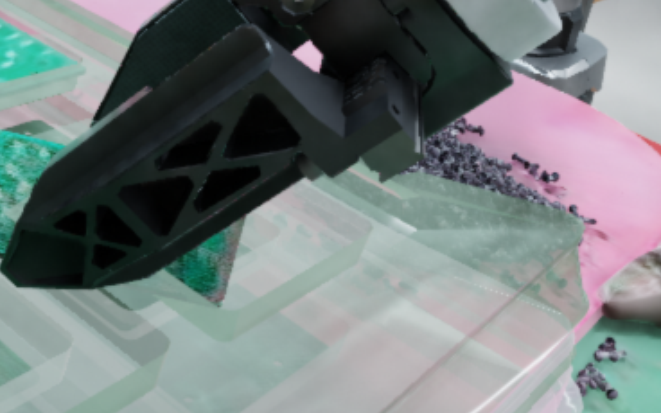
The image puts point (349, 124) at a depth of 15.4 centimeters.
Measured from the camera, the farther of point (58, 227) and point (600, 331) is point (600, 331).
Measured from the camera, point (306, 79) is 15.7 centimeters away.
From where the picture was taken, point (27, 234) is about 18.0 centimeters away.
The scene depth at point (277, 166) is 15.5 centimeters.
In camera coordinates, point (52, 219) has a depth of 17.0 centimeters.
